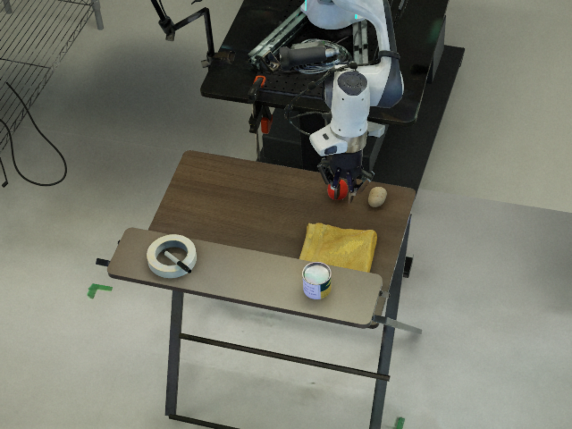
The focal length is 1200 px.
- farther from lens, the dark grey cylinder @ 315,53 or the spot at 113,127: spot at 113,127
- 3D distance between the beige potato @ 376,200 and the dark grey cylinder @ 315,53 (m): 0.49
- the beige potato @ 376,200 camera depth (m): 3.04
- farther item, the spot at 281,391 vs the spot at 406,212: spot at 281,391
